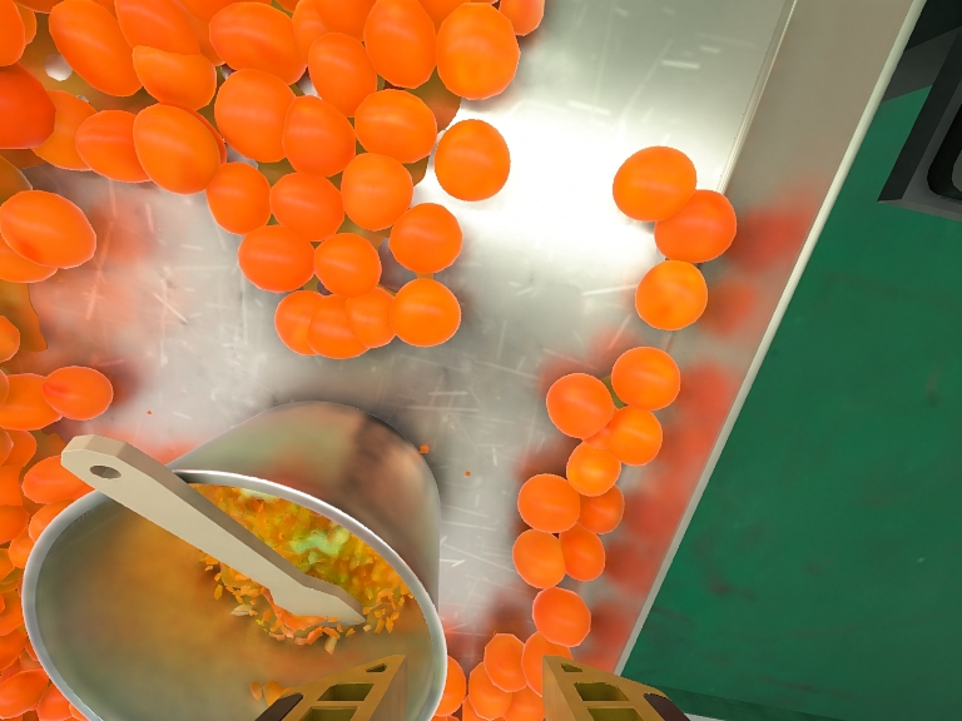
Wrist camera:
pixel (474, 60) relative offset (hand frame):
0.0 inches left / 8.1 inches up / 1.2 inches forward
side shift to align with pixel (82, 387):
7.7 inches left
Euclidean distance to pixel (175, 158) from fingertips:
8.1 inches
in-hand camera vertical offset from the gripper's centerline to pixel (82, 387):
3.2 inches up
